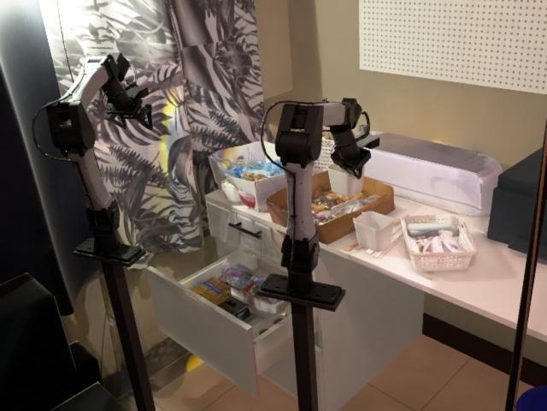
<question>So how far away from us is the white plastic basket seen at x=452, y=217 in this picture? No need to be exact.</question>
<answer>163 cm</answer>
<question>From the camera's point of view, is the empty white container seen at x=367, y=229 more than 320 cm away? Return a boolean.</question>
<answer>false</answer>
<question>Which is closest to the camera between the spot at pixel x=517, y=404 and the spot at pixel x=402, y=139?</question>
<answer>the spot at pixel x=517, y=404</answer>
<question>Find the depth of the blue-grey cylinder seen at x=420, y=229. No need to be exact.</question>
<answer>160 cm</answer>
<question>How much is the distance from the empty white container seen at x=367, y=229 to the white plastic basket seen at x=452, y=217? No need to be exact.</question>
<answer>27 cm</answer>
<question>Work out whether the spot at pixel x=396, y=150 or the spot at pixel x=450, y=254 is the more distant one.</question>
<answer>the spot at pixel x=396, y=150</answer>
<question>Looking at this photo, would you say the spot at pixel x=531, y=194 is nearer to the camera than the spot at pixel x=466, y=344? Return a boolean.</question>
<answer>true</answer>
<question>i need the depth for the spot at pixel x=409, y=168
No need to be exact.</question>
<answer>181 cm</answer>
